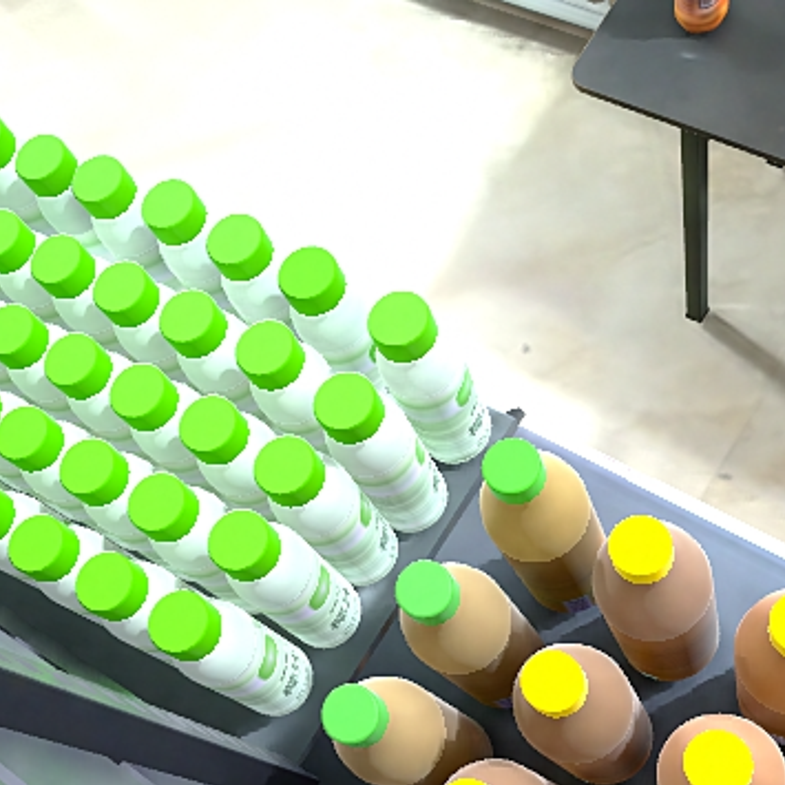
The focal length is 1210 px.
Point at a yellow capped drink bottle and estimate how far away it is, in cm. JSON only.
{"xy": [646, 571], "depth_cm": 57.1}
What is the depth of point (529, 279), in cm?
241.1
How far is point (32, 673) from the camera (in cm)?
49.2
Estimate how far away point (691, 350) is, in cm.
226.9
